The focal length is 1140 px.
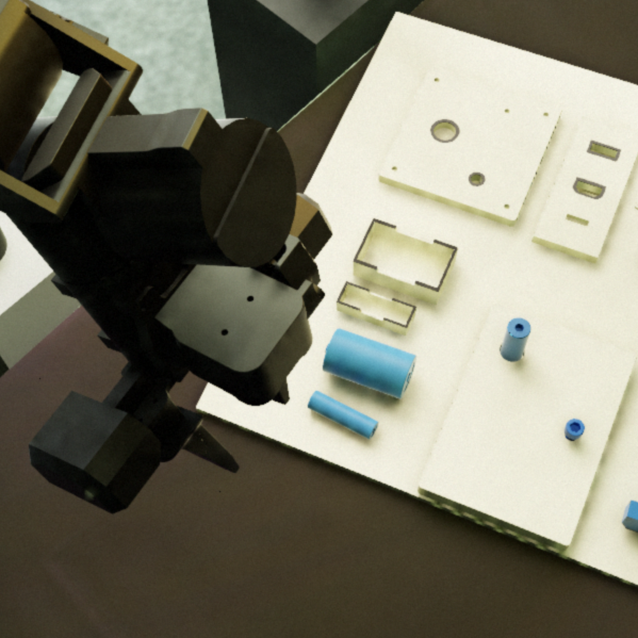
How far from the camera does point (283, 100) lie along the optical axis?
3.529 feet

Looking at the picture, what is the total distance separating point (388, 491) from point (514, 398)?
10.8cm

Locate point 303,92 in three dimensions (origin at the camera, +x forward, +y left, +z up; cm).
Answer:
(103.5, 1.5, 20.3)

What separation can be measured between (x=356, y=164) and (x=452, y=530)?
0.298 metres

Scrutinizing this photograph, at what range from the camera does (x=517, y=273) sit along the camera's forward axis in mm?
847

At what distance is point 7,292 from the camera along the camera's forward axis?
58.21 inches

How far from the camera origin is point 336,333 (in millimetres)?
793

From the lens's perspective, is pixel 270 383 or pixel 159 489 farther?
pixel 159 489

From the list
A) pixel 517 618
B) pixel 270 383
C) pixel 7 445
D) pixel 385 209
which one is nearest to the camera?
pixel 270 383

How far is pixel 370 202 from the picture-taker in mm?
877

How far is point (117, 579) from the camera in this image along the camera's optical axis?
75.6cm

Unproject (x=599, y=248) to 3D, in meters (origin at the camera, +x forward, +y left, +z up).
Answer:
(0.845, -0.205, 0.051)

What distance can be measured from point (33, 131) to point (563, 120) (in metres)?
0.533

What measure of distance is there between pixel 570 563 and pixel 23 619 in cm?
36.6

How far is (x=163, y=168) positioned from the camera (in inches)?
16.97

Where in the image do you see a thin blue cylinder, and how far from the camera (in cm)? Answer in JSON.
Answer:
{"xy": [366, 423], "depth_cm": 78.1}

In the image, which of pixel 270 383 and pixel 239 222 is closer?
pixel 239 222

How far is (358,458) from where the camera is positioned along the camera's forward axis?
78.5 centimetres

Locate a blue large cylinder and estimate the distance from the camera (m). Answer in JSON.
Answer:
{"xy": [357, 353], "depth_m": 0.785}
